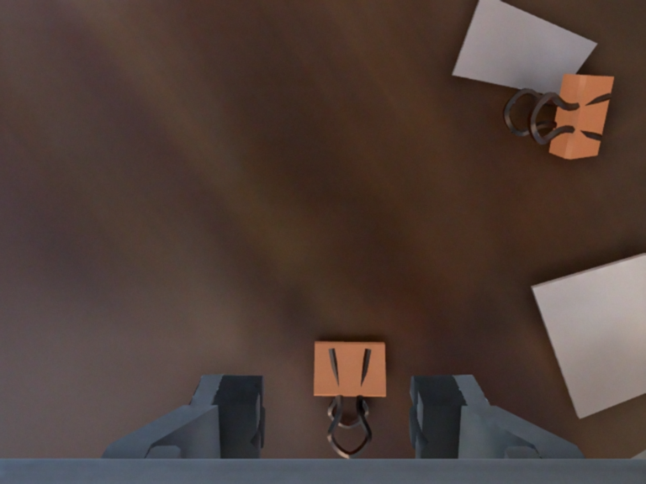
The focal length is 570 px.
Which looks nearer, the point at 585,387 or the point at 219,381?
the point at 219,381

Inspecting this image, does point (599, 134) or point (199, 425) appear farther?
point (599, 134)

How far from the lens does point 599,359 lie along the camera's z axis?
154 millimetres

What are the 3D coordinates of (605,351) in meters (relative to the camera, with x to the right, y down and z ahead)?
(0.076, 0.030, 0.154)

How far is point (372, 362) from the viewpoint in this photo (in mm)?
153

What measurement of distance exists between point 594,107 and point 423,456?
90 millimetres

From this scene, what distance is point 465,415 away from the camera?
0.121 m

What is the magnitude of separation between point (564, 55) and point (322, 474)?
0.111 metres

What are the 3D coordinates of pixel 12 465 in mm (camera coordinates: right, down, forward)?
(-48, 34, 87)

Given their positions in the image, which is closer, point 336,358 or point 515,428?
point 515,428

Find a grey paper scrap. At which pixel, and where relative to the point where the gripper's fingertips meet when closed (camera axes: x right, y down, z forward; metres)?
[486, 56], offset (0.036, -0.084, -0.006)

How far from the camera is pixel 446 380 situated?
0.133m

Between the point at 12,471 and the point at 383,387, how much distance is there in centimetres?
9.0

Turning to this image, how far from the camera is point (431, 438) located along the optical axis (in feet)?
0.407

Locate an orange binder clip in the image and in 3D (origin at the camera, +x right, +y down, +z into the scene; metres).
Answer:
(357, 358), at (0.009, 0.031, 0.153)

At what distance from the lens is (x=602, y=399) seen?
15.7cm

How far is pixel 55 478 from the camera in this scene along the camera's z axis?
0.084 meters

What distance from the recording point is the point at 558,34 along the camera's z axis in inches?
5.35
